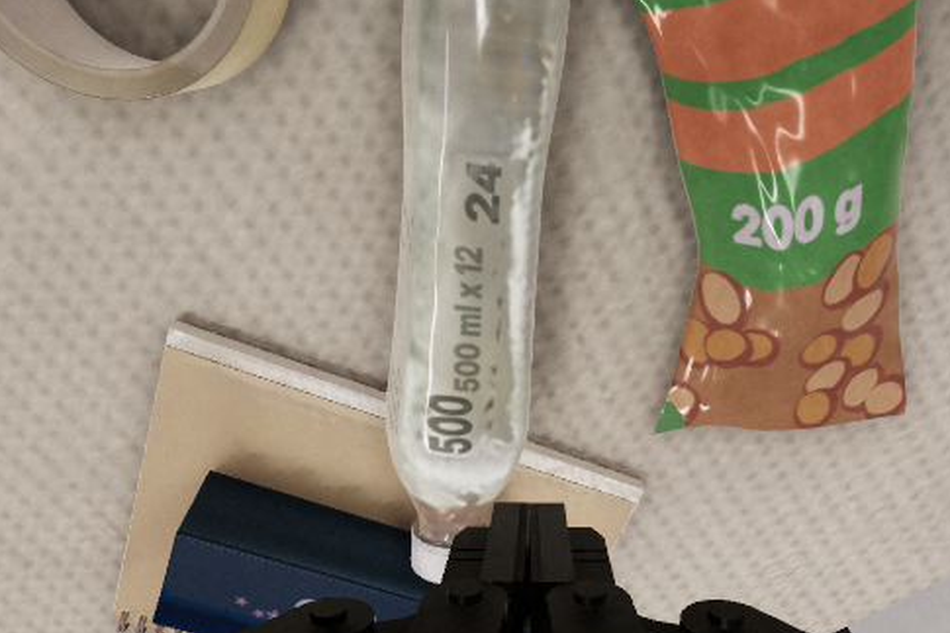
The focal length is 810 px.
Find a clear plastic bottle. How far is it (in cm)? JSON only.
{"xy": [473, 181], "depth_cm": 25.7}
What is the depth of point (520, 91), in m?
0.249
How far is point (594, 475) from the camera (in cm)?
35.5
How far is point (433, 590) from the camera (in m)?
0.117
